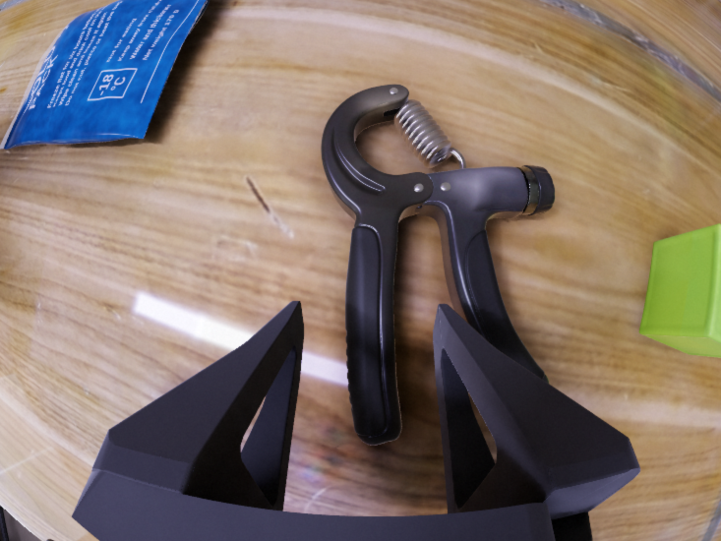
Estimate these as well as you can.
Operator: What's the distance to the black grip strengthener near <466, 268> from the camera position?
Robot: About 13.4 cm
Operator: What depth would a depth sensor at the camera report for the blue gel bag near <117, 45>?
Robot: About 15.5 cm
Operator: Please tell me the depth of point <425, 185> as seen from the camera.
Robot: About 13.9 cm
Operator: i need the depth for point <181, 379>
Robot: About 15.1 cm
